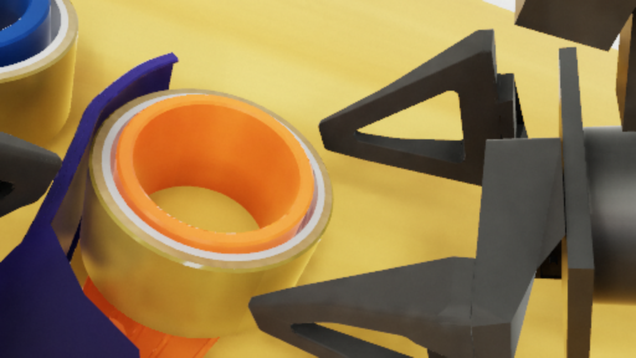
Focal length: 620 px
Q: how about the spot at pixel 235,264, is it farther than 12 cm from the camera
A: Yes
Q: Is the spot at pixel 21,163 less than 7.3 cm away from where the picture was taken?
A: No
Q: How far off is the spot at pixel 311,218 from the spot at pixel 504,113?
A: 8.5 cm
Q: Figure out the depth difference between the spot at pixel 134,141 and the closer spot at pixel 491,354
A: 6.7 cm
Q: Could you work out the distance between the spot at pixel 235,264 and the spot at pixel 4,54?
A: 11.8 cm
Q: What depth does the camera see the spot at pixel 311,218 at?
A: 23.2 cm
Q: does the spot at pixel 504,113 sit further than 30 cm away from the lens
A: No
